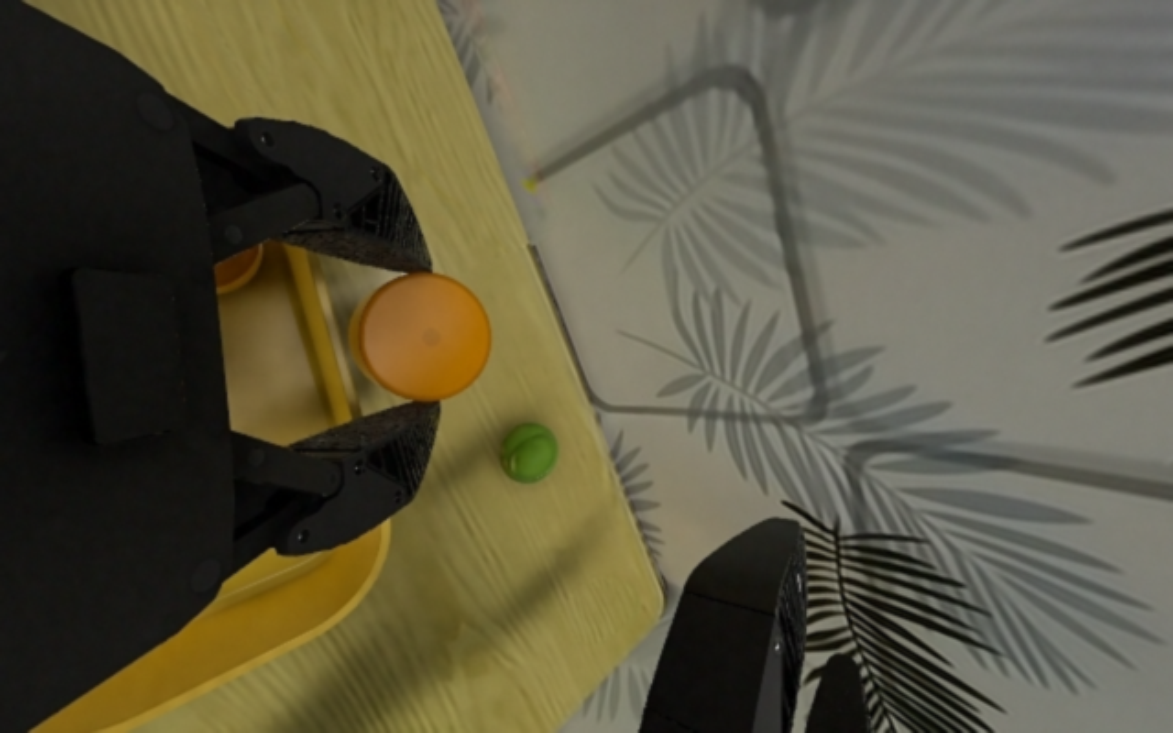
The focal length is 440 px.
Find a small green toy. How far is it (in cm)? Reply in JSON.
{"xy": [530, 460], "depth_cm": 31.8}
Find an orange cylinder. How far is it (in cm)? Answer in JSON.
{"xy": [413, 350], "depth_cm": 18.2}
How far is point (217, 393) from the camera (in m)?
0.069
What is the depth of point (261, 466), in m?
0.093
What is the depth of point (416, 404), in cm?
18.7
